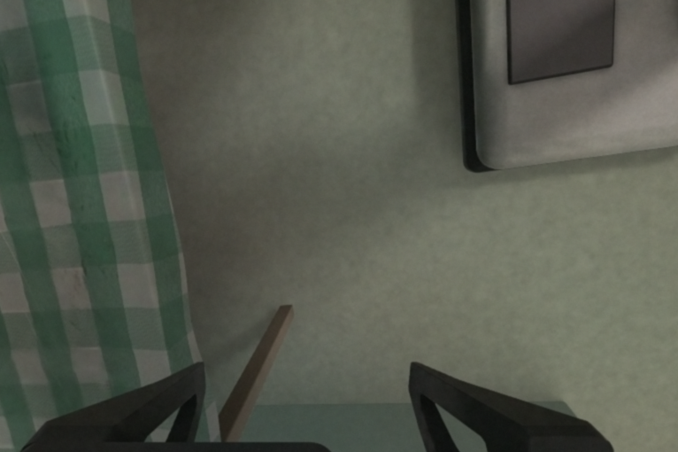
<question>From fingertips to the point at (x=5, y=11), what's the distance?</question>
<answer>Around 32.5 centimeters.</answer>
